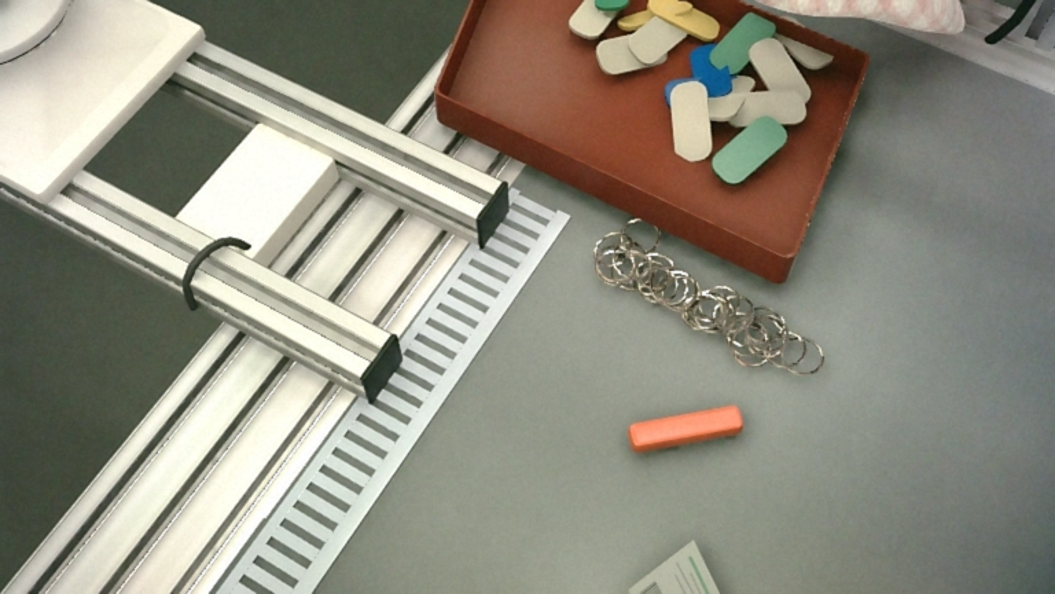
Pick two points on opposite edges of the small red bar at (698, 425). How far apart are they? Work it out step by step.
Real span ≈ 5.9 cm
Endpoints: (629, 439), (741, 418)
Apparent span = sqrt((741 - 629)^2 + (439 - 418)^2) = 114 px
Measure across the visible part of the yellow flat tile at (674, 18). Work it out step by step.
Real span ≈ 5.1 cm
Endpoints: (637, 13), (718, 24)
Apparent span = sqrt((718 - 637)^2 + (24 - 13)^2) = 82 px
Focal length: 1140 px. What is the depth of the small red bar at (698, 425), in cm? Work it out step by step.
Depth = focal length * real span / apparent span = 1140 * 5.9 / 114 = 59.0 cm
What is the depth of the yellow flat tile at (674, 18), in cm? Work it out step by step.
Depth = focal length * real span / apparent span = 1140 * 5.1 / 82 = 70.9 cm
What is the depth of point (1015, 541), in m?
0.562
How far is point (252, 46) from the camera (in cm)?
173.1
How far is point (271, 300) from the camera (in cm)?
61.0
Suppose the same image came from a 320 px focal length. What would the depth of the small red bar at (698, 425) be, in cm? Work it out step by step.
Depth = focal length * real span / apparent span = 320 * 5.9 / 114 = 16.6 cm
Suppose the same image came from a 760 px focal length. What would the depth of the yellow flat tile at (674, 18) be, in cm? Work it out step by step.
Depth = focal length * real span / apparent span = 760 * 5.1 / 82 = 47.3 cm
